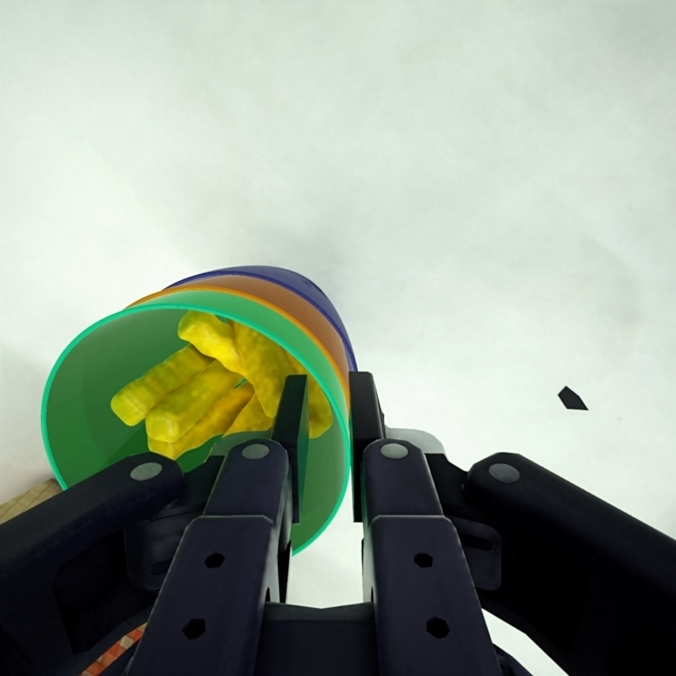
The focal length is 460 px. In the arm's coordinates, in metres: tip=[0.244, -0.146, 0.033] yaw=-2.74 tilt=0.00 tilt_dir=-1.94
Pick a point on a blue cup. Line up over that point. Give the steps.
Blue cup: pixel (264, 273)
Going straight down, the gripper lands at: (331, 360)
Offset right in the image ≈ -0.020 m
Offset up in the image ≈ 0.036 m
Image right, in the arm's axes = (cos(yaw), sin(yaw)) = (cos(-2.74), sin(-2.74)) = (-0.920, -0.391)
Image up, in the arm's axes = (-sin(yaw), cos(yaw)) = (0.391, -0.920)
Move = offset right × image right + offset up × image up = -0.020 × (-0.920, -0.391) + 0.036 × (0.391, -0.920) = (0.032, -0.025) m
Goal = tip + move = (0.244, -0.146) + (0.032, -0.025) = (0.276, -0.171) m
Distance to move = √(0.032² + (-0.025)²) = 0.041 m
Already lined up (within 0.02 m)? 0.041 ≥ 0.02, so no
